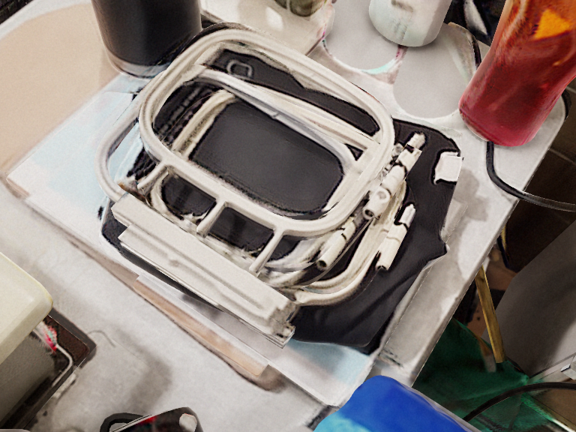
Between the embroidery hoop at (148,245) and pixel (309,48), how far is it?
a: 554 mm
b: 279 mm
c: 141 mm
b
How far away does the embroidery hoop at (148,245) sit from the point where this was shot?
a: 214 mm
b: 1065 mm
c: 624 mm
d: 366 mm
d
Say which is more distant from the camera: pixel (309,48) or pixel (363,267).
a: pixel (363,267)
b: pixel (309,48)
b
distance pixel (363,267) and pixel (160,162)
a: 234 mm
b: 346 mm
c: 158 mm
c
what depth is pixel (160,162) at
a: 603 mm
b: 406 mm
c: 273 mm
b
What depth does the camera see pixel (194,242) at?
a: 229 mm
b: 370 mm
b
What's the depth to pixel (98,123)?
a: 1071 mm
b: 495 mm
c: 229 mm
b
Between pixel (525,371) and pixel (98,123), what's the distance?
a: 856 mm
b: 572 mm
b
